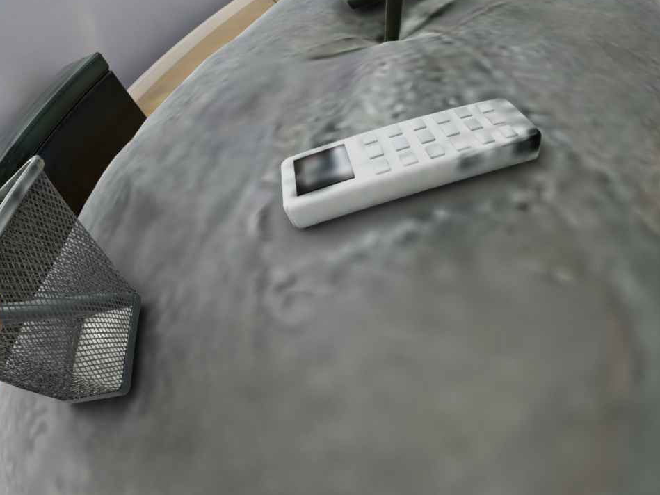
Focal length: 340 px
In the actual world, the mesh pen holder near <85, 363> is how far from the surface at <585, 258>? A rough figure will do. 0.29m
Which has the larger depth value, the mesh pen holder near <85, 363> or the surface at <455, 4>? the surface at <455, 4>
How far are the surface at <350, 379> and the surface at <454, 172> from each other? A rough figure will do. 0.11m
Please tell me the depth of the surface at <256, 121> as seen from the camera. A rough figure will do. 0.25m
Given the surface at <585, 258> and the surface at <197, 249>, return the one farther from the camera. the surface at <197, 249>
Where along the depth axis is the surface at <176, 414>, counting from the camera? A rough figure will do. 0.14m
